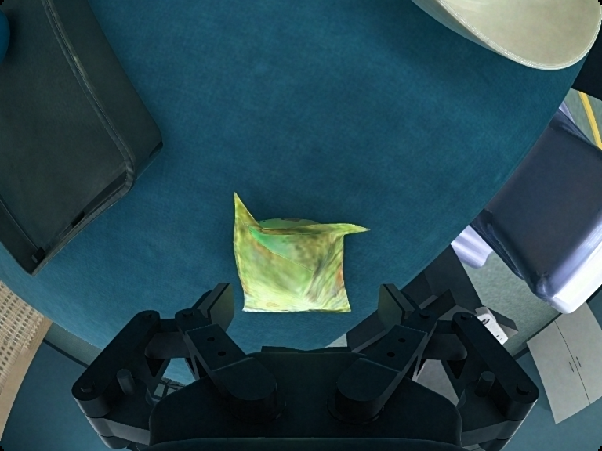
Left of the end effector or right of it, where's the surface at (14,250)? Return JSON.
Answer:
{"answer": "left"}
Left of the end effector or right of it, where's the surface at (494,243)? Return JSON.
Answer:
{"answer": "right"}
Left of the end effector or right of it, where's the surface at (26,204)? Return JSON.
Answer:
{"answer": "left"}
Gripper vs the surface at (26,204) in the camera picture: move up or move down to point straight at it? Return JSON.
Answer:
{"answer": "up"}
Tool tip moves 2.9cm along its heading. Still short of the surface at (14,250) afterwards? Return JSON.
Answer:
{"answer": false}
